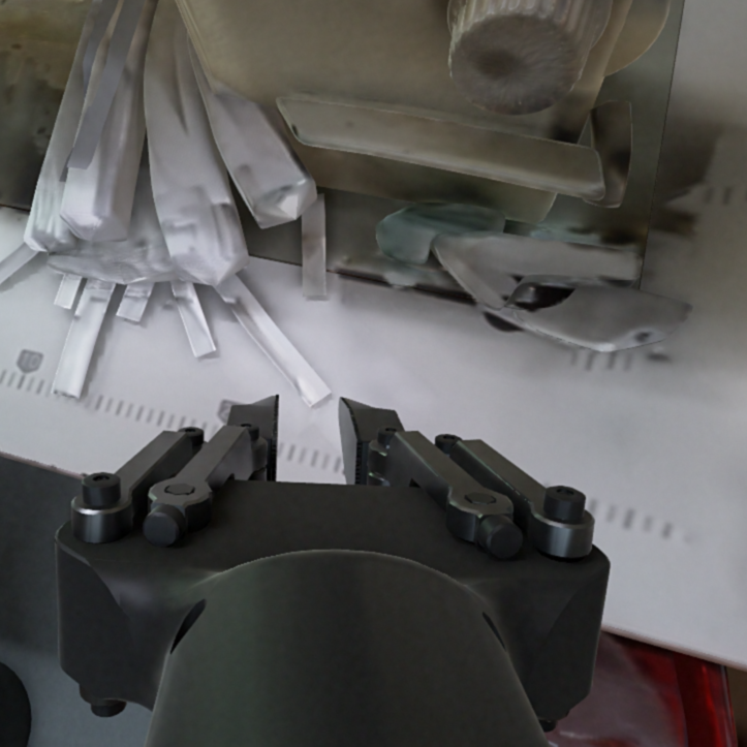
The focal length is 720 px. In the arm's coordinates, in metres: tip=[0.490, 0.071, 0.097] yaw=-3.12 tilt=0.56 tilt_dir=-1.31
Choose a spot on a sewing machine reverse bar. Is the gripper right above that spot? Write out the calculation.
Sewing machine reverse bar: pixel (438, 138)
Where the gripper would land: (326, 445)
Error right in the picture ~ 0.045 m
Error up in the picture ~ 0.092 m
Picture right, in the arm's axes = (cos(yaw), sin(yaw)) = (cos(-3.12), sin(-3.12)) = (-1.000, -0.022)
Picture up, in the arm's axes = (-sin(yaw), cos(yaw)) = (0.022, -1.000)
Move = error right * picture right + error up * picture up = 0.045 * (-1.000, -0.022) + 0.092 * (0.022, -1.000) = (-0.043, -0.093) m
Goal = tip + move = (0.490, 0.071) + (-0.043, -0.093) = (0.447, -0.022) m
Length of the move = sqrt((-0.043)**2 + (-0.093)**2) = 0.102 m
Lined up (within 0.02 m)? 0.102 >= 0.02, so no
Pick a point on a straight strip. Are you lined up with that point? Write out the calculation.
Straight strip: pixel (88, 306)
Where the gripper would land: (326, 445)
Error right in the picture ~ -0.111 m
Error up in the picture ~ 0.064 m
Picture right, in the arm's axes = (cos(yaw), sin(yaw)) = (cos(-3.12), sin(-3.12)) = (-1.000, -0.022)
Picture up, in the arm's axes = (-sin(yaw), cos(yaw)) = (0.022, -1.000)
Move = error right * picture right + error up * picture up = -0.111 * (-1.000, -0.022) + 0.064 * (0.022, -1.000) = (0.112, -0.062) m
Goal = tip + move = (0.490, 0.071) + (0.112, -0.062) = (0.602, 0.009) m
Length of the move = sqrt(0.112**2 + (-0.062)**2) = 0.128 m
Lined up (within 0.02 m)? 0.128 >= 0.02, so no
